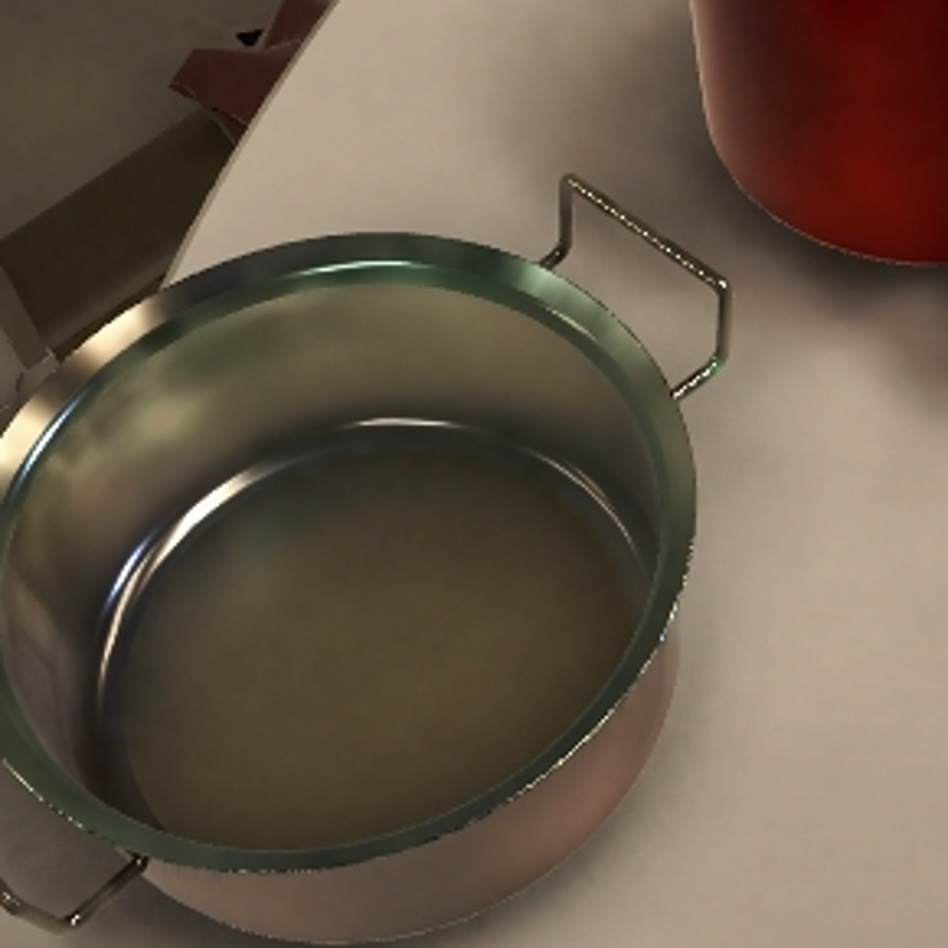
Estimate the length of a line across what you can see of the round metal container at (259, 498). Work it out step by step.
Real size ~ 10.0 cm
Opposite edges: (242, 930), (357, 232)
Size in pixels = sqrt((357 - 242)**2 + (930 - 232)**2) = 707 px
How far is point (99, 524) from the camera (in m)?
0.294
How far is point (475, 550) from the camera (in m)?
0.294
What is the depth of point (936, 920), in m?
0.249
